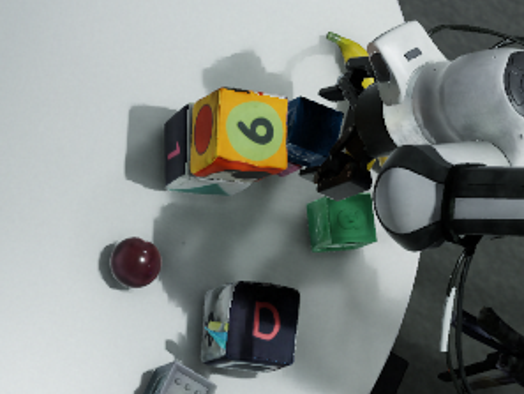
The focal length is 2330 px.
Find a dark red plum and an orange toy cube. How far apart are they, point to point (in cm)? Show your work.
Dark red plum: at (134, 267), depth ≈ 240.4 cm
Orange toy cube: at (235, 152), depth ≈ 235.0 cm
Gap in the image plane ≈ 15.8 cm
Depth gap = 240.4 - 235.0 = 5.4 cm
Distance = √(gap in the image plane² + depth gap²) = √(15.8² + 5.4²) = 16.7 cm
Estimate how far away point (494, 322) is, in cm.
251.0
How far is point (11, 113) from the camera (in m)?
2.424
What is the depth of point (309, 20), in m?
2.597
